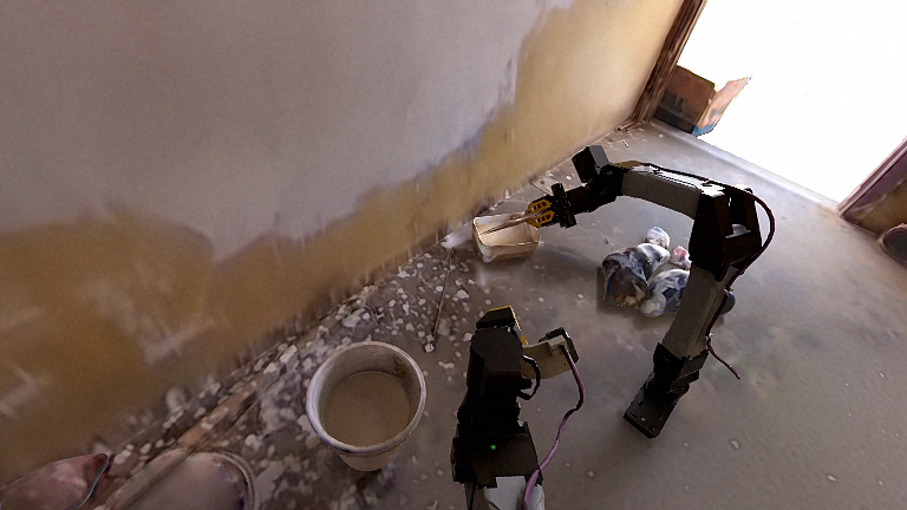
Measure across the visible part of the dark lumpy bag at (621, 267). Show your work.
Actual size ~ 13.0 cm
Opposite edges: (604, 257), (647, 282)
Size in the image = sqrt((647 - 604)**2 + (282 - 257)**2) = 50 px
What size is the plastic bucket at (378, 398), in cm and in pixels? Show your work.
Actual size ~ 18.2 cm
Opposite edges: (329, 447), (401, 350)
Size in the image = sqrt((401 - 329)**2 + (447 - 350)**2) = 121 px
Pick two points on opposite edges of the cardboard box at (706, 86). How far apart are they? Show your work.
Actual size ~ 35.0 cm
Opposite edges: (684, 131), (719, 61)
Size in the image = sqrt((719 - 684)**2 + (131 - 61)**2) = 78 px
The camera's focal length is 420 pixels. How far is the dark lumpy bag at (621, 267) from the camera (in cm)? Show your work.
Distance from the camera = focal length * actual size / size in the image = 420 * 13.0 / 50 = 109.2 cm
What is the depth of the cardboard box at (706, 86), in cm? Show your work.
Distance from the camera = focal length * actual size / size in the image = 420 * 35.0 / 78 = 188.5 cm
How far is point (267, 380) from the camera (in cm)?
81.9
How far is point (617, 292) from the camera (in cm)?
106.2
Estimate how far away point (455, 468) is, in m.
0.426
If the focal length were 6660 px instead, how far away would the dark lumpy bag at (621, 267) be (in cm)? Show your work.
Distance from the camera = focal length * actual size / size in the image = 6660 * 13.0 / 50 = 1731.6 cm
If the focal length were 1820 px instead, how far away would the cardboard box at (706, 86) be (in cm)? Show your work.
Distance from the camera = focal length * actual size / size in the image = 1820 * 35.0 / 78 = 816.7 cm
